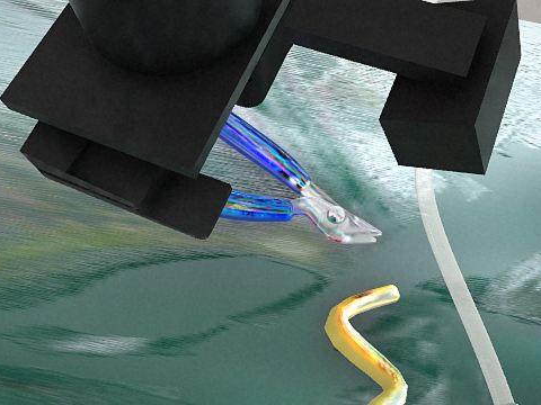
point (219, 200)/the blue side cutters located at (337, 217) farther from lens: the blue side cutters located at (337, 217)
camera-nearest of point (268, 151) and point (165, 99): point (165, 99)
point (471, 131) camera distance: 0.125 metres
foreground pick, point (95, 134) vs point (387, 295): point (95, 134)
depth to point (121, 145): 0.141 metres
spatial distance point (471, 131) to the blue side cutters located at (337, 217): 0.123 metres
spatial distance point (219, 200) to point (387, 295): 0.108 metres
